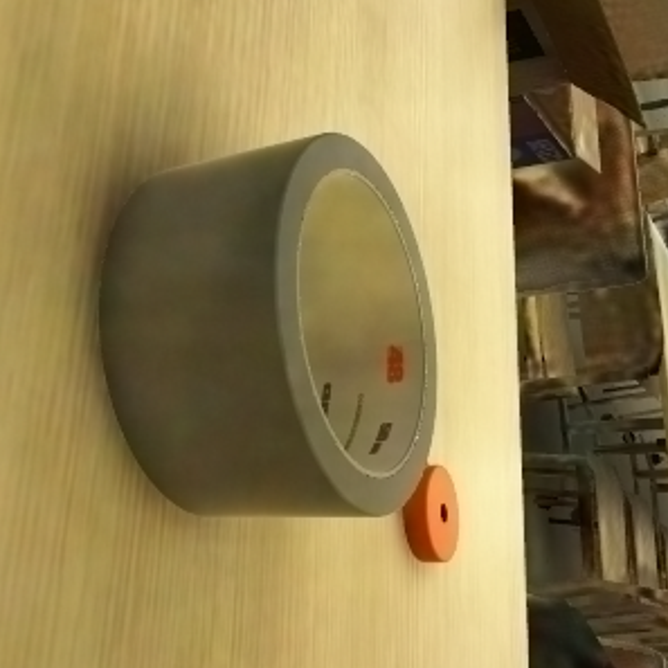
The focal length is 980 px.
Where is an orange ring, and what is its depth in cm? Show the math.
Location: (439, 545)
Edge pixels: (430, 465), (430, 562)
Apparent span = 562 − 465 = 97 px
True span ≈ 3.5 cm
Depth = focal length × true span / apparent span = 980 × 3.5 / 97 = 35.4 cm
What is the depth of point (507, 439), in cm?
49.6
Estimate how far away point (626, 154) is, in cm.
109.6
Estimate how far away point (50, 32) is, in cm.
22.9
